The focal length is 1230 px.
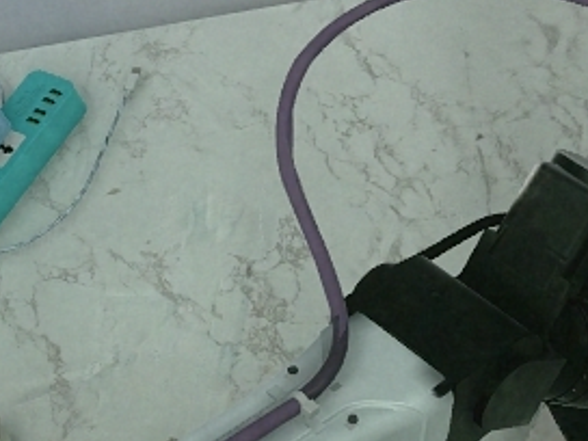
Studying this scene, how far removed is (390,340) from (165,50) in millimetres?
617

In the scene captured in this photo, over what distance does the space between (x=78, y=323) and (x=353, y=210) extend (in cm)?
22.3

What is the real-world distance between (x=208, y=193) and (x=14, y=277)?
0.540 feet

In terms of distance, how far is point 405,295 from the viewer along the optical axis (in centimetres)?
52.8

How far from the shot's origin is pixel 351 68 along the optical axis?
1.01 metres

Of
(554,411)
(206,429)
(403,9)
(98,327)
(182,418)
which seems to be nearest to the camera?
(206,429)

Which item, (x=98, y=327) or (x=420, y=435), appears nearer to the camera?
(x=420, y=435)

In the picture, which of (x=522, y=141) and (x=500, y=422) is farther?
(x=522, y=141)

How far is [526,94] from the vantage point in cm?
96.0

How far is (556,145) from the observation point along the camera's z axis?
927mm

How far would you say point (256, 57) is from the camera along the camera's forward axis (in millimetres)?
1045

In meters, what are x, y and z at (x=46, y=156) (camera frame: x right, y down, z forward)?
(-0.204, -0.053, 1.029)

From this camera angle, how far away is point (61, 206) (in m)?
1.01

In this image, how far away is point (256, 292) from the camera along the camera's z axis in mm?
919

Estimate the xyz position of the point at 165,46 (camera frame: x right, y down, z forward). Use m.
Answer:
(-0.112, -0.151, 1.075)

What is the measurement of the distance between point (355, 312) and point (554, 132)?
46.1 centimetres

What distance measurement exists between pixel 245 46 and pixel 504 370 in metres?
0.60

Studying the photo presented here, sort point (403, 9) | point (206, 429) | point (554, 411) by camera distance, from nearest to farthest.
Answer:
point (206, 429), point (554, 411), point (403, 9)

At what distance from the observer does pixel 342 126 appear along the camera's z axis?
38.74 inches

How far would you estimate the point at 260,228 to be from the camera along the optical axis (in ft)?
3.12

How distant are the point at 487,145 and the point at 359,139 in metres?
0.10

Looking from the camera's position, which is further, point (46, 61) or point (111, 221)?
point (46, 61)

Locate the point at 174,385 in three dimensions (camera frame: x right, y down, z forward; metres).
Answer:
(-0.086, 0.118, 0.893)
